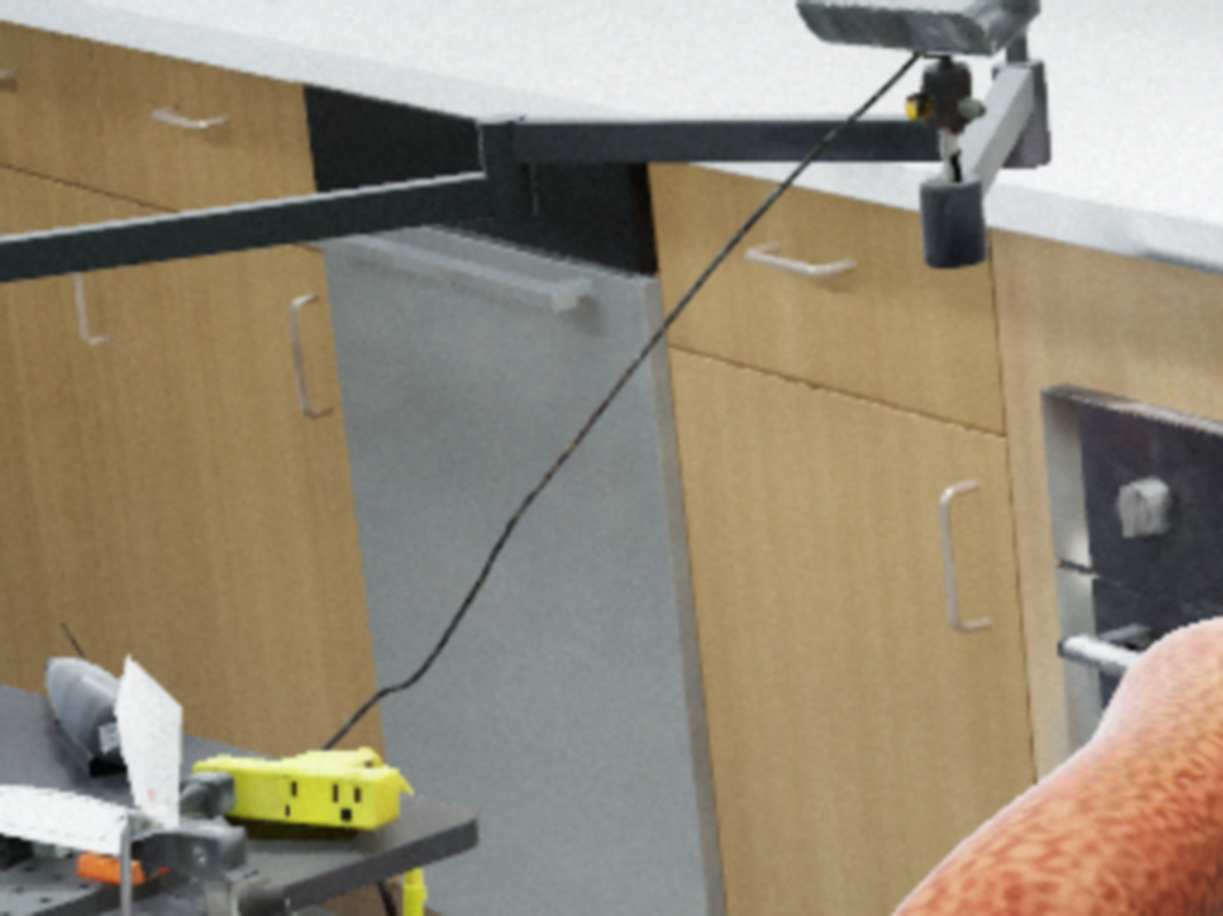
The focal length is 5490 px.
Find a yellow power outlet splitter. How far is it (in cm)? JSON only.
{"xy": [304, 786], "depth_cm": 288.0}
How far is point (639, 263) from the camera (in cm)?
412.4
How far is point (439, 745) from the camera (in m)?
4.654
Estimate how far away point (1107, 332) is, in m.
3.599
